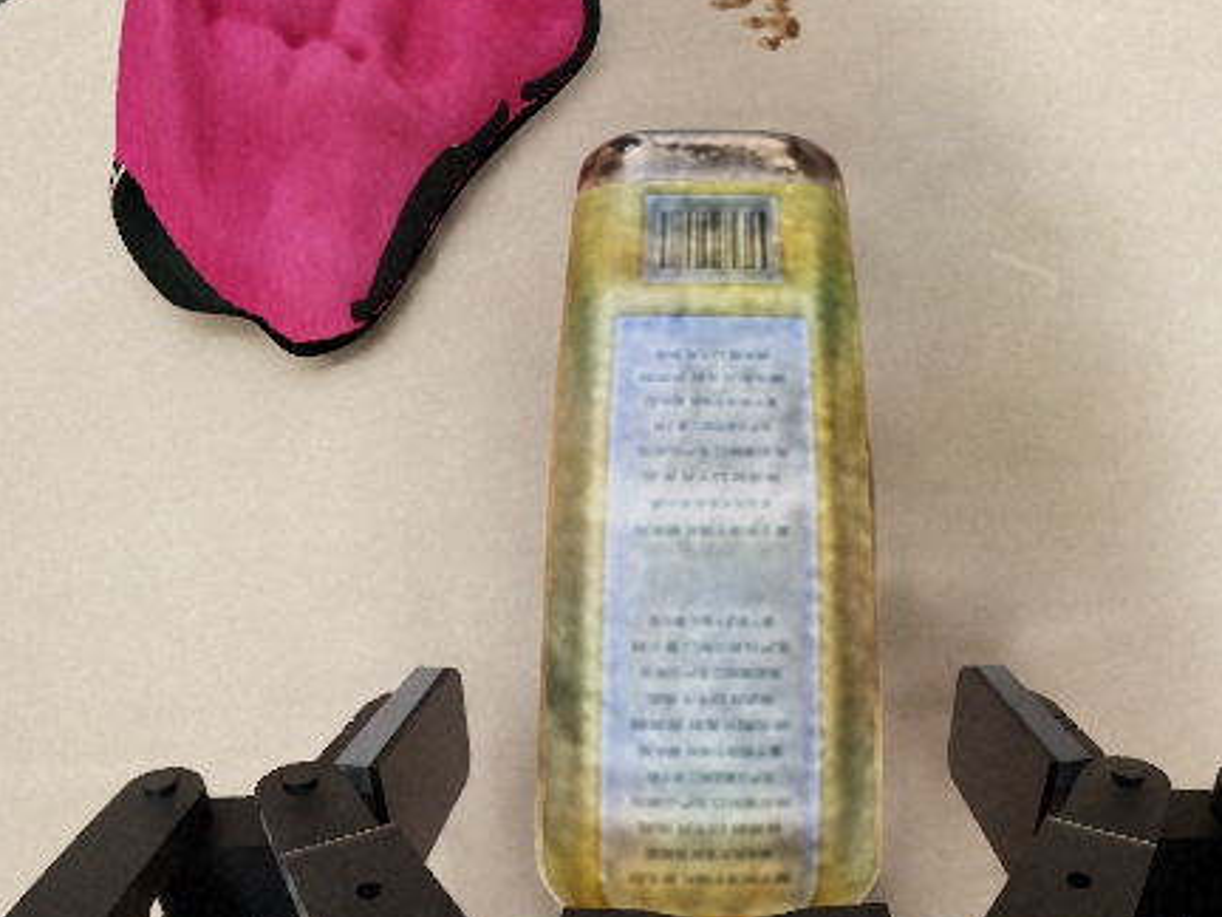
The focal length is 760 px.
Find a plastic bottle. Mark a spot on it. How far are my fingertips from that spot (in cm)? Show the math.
Where the fingertips would meet: at (710, 708), depth ≈ 13.0 cm
Plastic bottle: at (745, 536), depth ≈ 12.3 cm
Ahead = object depth − fingertip depth = 12.3 − 13.0 = -0.7 cm
Right of the fingertips ≈ 0.5 cm
Down from the fingertips ≈ -3.1 cm
Straight-line distance = √(ahead² + right² + down²) = √((-0.7)² + 0.5² + (-3.1)²) = 3.2 cm
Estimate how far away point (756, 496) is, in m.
0.124
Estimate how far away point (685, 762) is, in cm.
11.3
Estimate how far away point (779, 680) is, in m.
0.117
